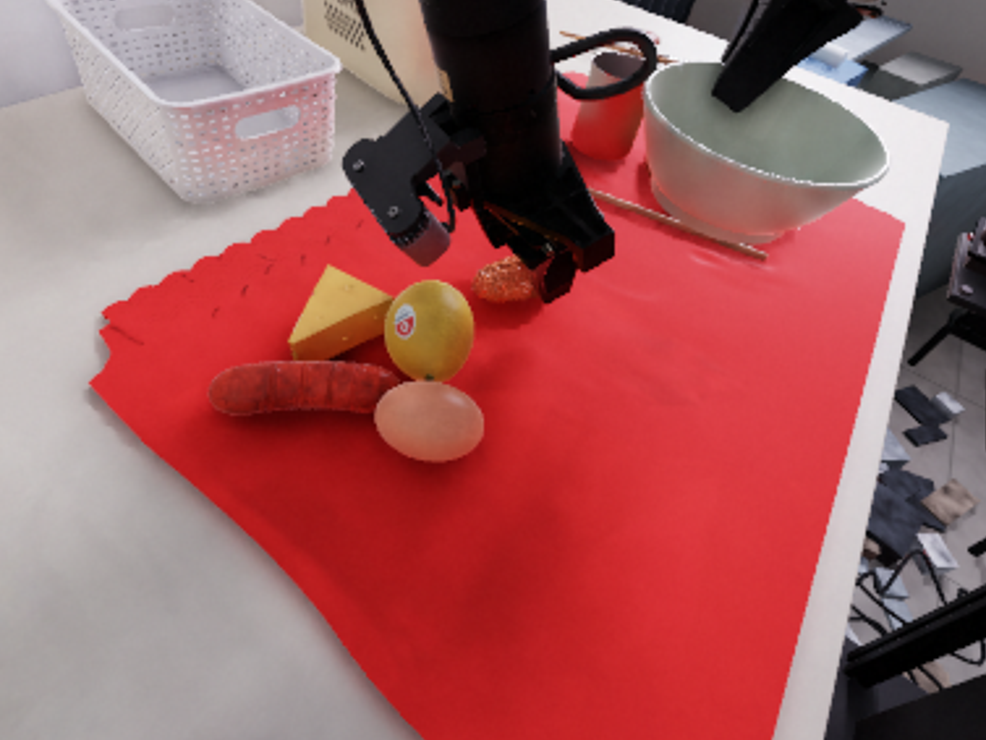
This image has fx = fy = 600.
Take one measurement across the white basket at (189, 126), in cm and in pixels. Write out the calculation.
Actual size: about 19.3 cm
Opposite edges: (94, 109), (305, 39)
Apparent size = sqrt((305 - 94)^2 + (109 - 39)^2) = 222 px
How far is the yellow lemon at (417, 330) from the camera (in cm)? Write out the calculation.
Actual size: about 5.1 cm
Opposite edges: (384, 330), (472, 330)
Apparent size = 472 - 384 = 88 px
Depth = focal length * actual size / apparent size = 600 * 5.1 / 88 = 34.8 cm
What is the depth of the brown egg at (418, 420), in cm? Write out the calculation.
Actual size: about 5.6 cm
Opposite edges: (374, 420), (483, 420)
Apparent size = 483 - 374 = 109 px
Depth = focal length * actual size / apparent size = 600 * 5.6 / 109 = 30.8 cm
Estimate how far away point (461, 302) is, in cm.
35.0
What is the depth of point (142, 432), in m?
0.314
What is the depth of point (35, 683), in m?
0.237
